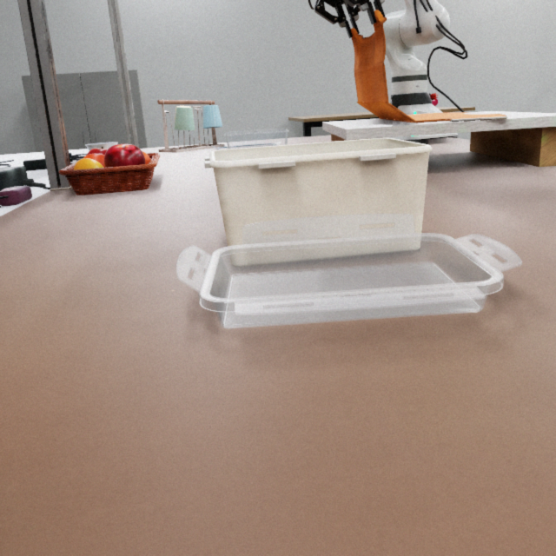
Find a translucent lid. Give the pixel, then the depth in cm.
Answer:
(451, 268), 46.3 cm

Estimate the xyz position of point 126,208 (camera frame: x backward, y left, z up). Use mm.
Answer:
(-904, 256, 117)

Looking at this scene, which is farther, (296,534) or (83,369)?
(83,369)

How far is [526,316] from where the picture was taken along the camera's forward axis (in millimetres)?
381

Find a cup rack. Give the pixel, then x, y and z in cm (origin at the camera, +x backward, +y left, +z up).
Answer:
(171, 102), at (-198.6, 39.5, 65.2)

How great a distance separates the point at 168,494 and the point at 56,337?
0.21 meters

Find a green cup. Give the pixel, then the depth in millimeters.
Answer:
(183,121), 1942 millimeters

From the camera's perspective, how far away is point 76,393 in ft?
1.03

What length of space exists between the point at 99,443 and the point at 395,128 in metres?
0.89

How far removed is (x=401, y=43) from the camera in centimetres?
166.7

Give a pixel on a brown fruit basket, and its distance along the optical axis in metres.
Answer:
(91, 177), 1.062 metres

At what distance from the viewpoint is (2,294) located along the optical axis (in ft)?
1.65

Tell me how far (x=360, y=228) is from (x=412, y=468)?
33.2 cm

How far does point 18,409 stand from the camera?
30.2 centimetres

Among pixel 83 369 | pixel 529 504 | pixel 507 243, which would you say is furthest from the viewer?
pixel 507 243

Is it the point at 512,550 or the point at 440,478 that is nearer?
the point at 512,550

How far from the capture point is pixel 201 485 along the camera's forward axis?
232mm

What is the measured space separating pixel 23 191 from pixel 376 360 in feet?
3.05

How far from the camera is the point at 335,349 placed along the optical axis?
0.35 meters

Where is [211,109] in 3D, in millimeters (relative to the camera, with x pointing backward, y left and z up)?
(-2020, 251, 634)

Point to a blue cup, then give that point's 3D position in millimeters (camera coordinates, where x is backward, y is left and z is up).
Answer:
(213, 113), at (-2023, 244, 622)

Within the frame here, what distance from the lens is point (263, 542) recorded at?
20.0 cm
